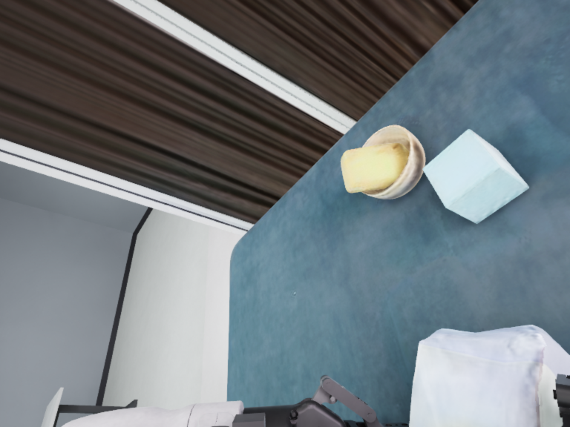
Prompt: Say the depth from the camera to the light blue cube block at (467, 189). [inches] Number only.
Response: 15.6

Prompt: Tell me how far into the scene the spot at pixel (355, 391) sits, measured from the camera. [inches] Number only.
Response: 20.5

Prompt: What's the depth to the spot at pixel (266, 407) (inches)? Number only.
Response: 13.9

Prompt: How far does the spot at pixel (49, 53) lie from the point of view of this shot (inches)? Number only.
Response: 32.7

